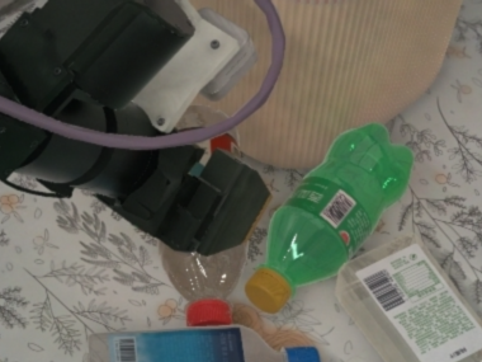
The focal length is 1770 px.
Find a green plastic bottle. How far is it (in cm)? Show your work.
Pixel: (349, 174)
Opposite edges: (300, 182), (366, 238)
Size in pixels = √((366 - 300)² + (238 - 182)²) = 87 px
True size ≈ 6.1 cm
Distance = focal length × true size / size in pixels = 1770 × 6.1 / 87 = 124.1 cm
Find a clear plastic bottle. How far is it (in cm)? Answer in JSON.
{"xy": [458, 347], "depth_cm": 118.1}
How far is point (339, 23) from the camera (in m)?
1.161
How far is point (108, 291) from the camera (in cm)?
123.7
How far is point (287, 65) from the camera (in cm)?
119.8
